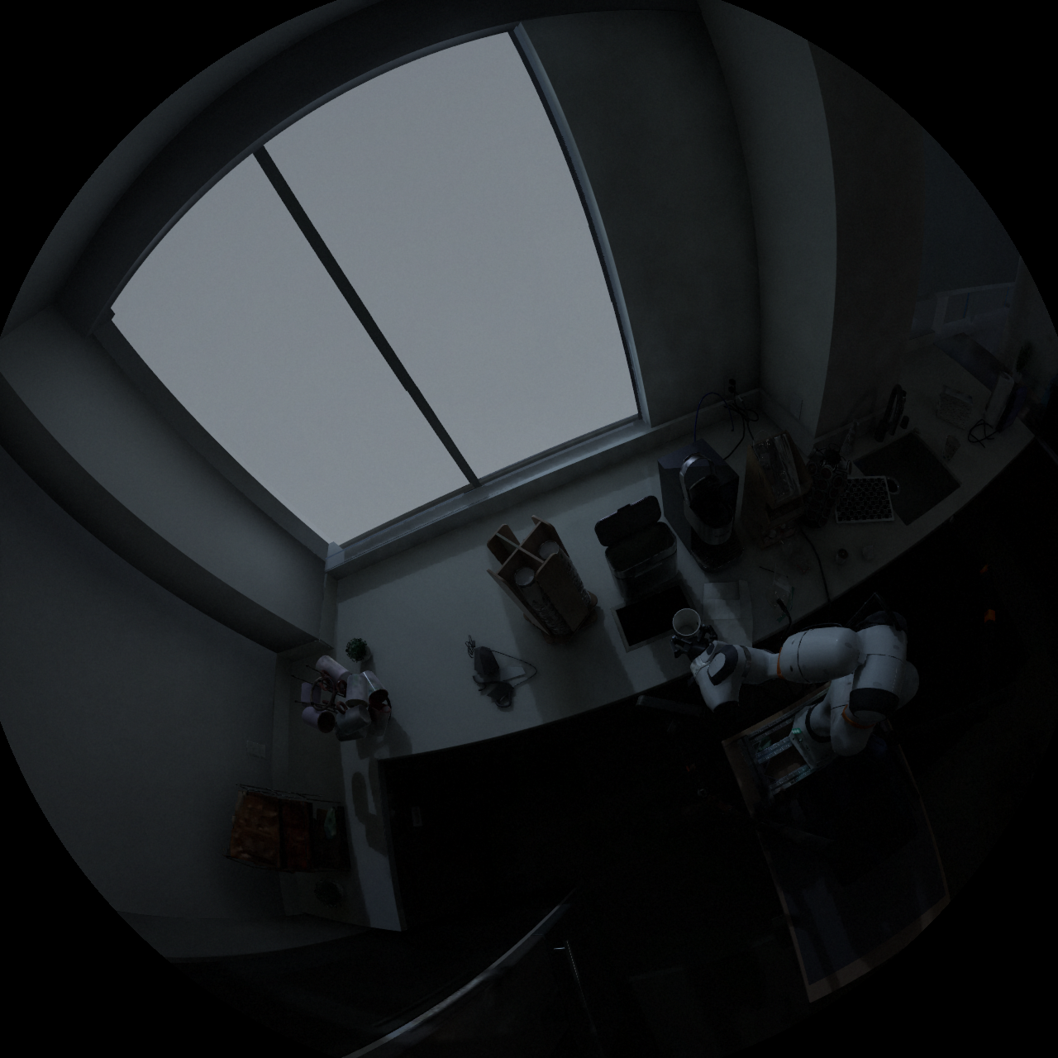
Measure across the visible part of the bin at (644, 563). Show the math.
True span ≈ 24.5 cm
Edges: (607, 562), (671, 530)
Span in the image = √((671 - 607)² + (562 - 530)²) = 72 px
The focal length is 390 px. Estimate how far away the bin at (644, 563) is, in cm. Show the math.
Distance from the camera = focal length × true span / span in the image = 390 × 24.5 / 72 = 132.7 cm
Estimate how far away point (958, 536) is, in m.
0.646
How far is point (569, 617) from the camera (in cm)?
128.5
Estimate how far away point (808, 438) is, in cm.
135.9
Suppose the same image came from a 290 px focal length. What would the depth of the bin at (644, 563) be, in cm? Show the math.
Distance from the camera = focal length × true span / span in the image = 290 × 24.5 / 72 = 98.7 cm
